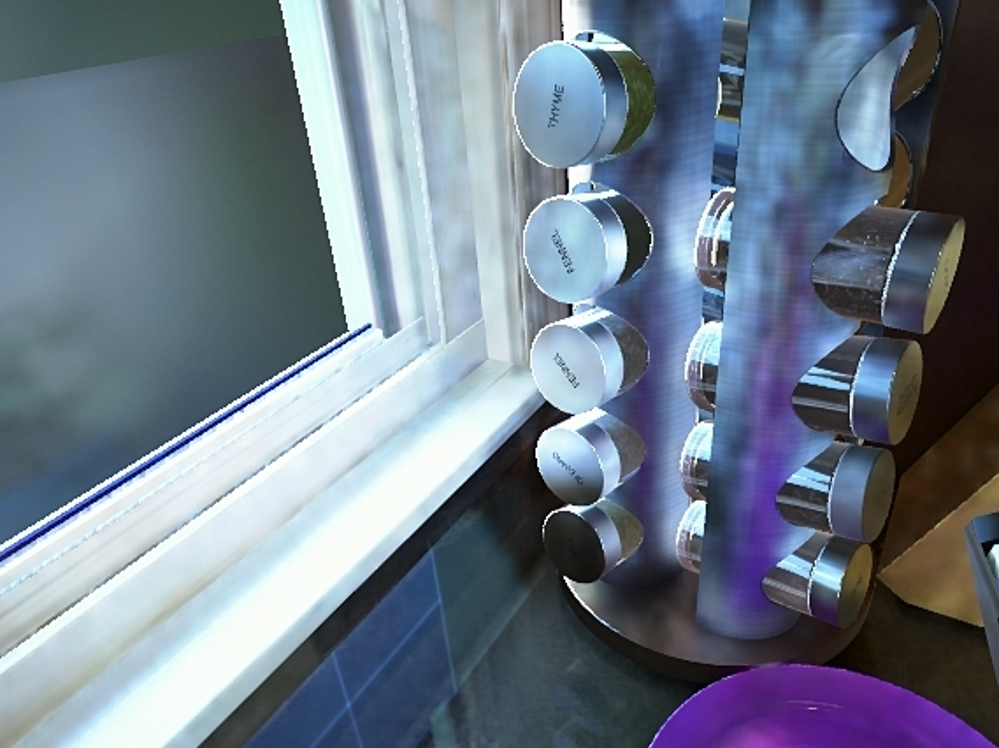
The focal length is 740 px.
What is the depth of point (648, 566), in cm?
42.2
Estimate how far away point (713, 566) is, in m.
0.376
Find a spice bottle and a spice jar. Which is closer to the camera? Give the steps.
Spice bottle: at (859, 250), depth ≈ 26.8 cm
Spice jar: at (587, 362), depth ≈ 32.5 cm
Compare the depths: 26.8 < 32.5
Answer: spice bottle
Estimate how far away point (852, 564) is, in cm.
35.4
